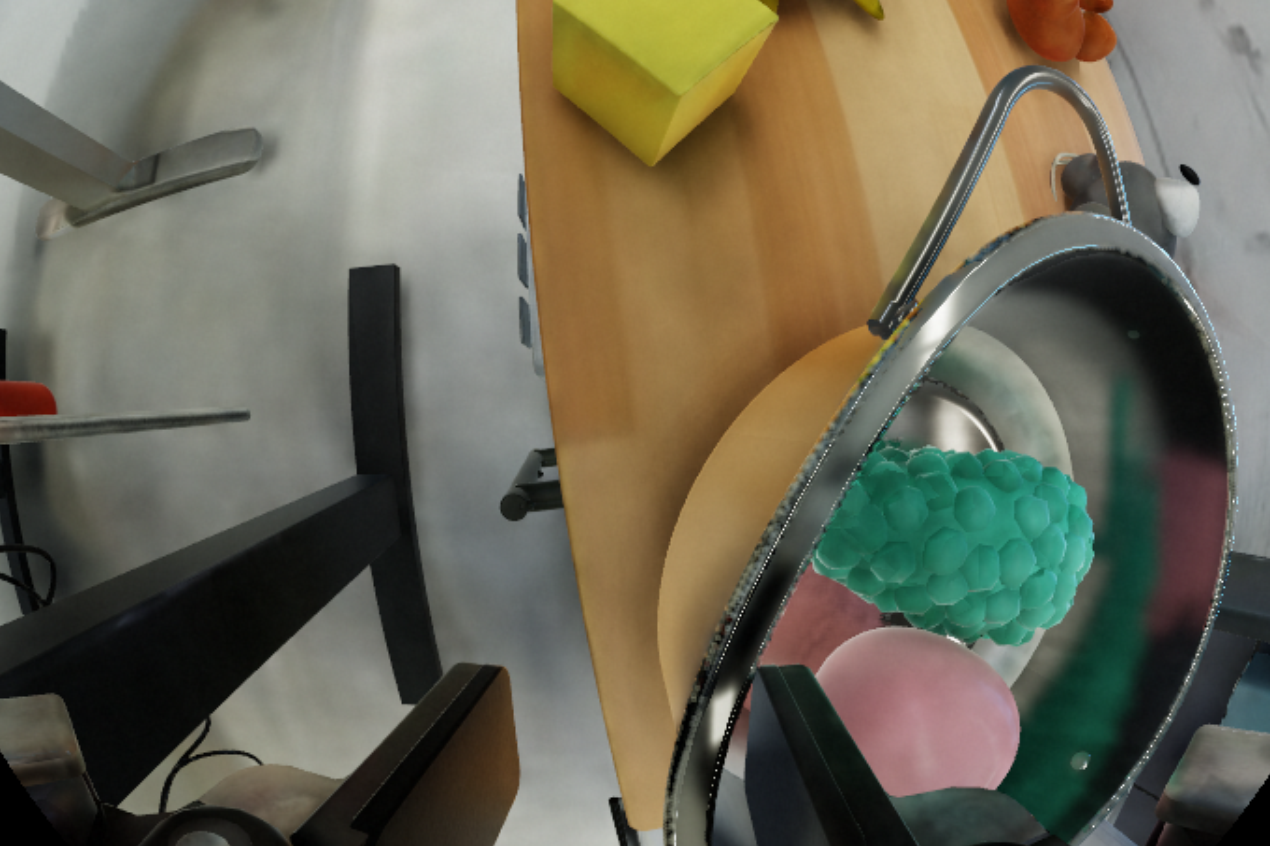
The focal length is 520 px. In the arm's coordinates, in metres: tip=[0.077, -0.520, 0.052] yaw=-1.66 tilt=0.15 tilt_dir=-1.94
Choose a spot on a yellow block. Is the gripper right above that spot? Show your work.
Yellow block: pixel (652, 81)
Going straight down, the gripper lands at: (601, 606)
Gap right in the picture ≈ 0.006 m
Gap up in the picture ≈ 0.093 m
Picture right, in the arm's axes = (cos(yaw), sin(yaw)) = (cos(-1.66), sin(-1.66)) = (-0.089, -0.996)
Picture up, in the arm's axes = (-sin(yaw), cos(yaw)) = (0.996, -0.089)
Move = gap right × picture right + gap up × picture up = 0.006 × (-0.089, -0.996) + 0.093 × (0.996, -0.089) = (0.092, -0.014) m
Target = tip + move = (0.077, -0.520) + (0.092, -0.014) = (0.169, -0.534) m
Distance to move = √(0.092² + (-0.014)²) = 0.093 m
Lined up (within 0.02 m)? 0.093 ≥ 0.02, so no
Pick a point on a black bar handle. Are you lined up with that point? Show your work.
Black bar handle: pixel (516, 503)
Going straight down, the gripper lands at: (601, 606)
Gap right in the picture ≈ -0.030 m
Gap up in the picture ≈ -0.010 m, ignoring height (the point only appears above the landing spot because of the viewpoint)
Picture right, in the arm's axes = (cos(yaw), sin(yaw)) = (cos(-1.66), sin(-1.66)) = (-0.089, -0.996)
Picture up, in the arm's axes = (-sin(yaw), cos(yaw)) = (0.996, -0.089)
Move = gap right × picture right + gap up × picture up = -0.030 × (-0.089, -0.996) + (-0.010) × (0.996, -0.089) = (-0.007, 0.031) m
Target = tip + move = (0.077, -0.520) + (-0.007, 0.031) = (0.070, -0.489) m
Distance to move = √((-0.007)² + 0.031²) = 0.032 m
Lined up (within 0.02 m)? 0.032 ≥ 0.02, so no
